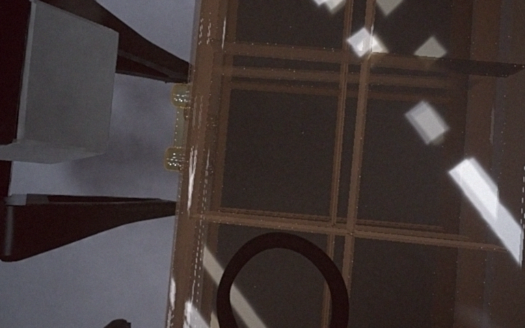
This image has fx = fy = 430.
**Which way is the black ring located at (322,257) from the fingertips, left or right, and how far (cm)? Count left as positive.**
-1.3

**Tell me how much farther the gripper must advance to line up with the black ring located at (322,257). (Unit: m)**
0.045

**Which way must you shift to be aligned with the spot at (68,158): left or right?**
left

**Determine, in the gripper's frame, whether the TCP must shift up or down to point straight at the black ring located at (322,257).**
down

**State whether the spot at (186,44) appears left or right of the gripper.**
left

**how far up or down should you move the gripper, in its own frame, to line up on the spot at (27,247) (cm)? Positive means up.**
-1.8

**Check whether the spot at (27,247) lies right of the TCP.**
No

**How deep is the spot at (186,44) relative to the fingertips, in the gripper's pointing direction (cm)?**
20.0

